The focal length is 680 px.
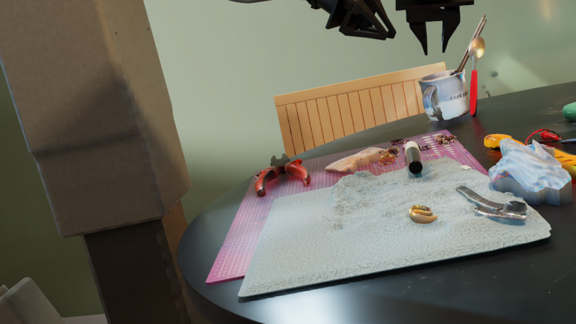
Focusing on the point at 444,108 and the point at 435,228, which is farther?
the point at 444,108

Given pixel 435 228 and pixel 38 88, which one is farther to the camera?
pixel 38 88

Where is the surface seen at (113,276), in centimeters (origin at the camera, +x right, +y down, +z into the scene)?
(-24.8, 16.2, 96.2)

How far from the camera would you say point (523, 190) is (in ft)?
2.114

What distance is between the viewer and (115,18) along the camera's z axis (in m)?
0.884

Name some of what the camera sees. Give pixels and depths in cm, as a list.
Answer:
- mug (444, 96): 109.8 cm
- spoon (477, 46): 111.1 cm
- gold ring (422, 215): 63.2 cm

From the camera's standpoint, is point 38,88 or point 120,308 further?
point 120,308

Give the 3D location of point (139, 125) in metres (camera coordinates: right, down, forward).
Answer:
(-0.195, -0.048, 0.890)

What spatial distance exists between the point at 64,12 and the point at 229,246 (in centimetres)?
37.4

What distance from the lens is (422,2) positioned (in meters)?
0.910

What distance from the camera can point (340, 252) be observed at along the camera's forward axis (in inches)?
24.14

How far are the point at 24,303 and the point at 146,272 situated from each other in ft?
0.757

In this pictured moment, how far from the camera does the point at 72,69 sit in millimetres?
867

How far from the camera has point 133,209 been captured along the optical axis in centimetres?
91.3

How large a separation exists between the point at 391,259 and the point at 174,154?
51.6cm

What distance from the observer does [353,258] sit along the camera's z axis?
1.940 ft

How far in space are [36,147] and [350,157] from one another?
42.3cm

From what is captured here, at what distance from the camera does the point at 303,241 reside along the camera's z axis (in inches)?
26.22
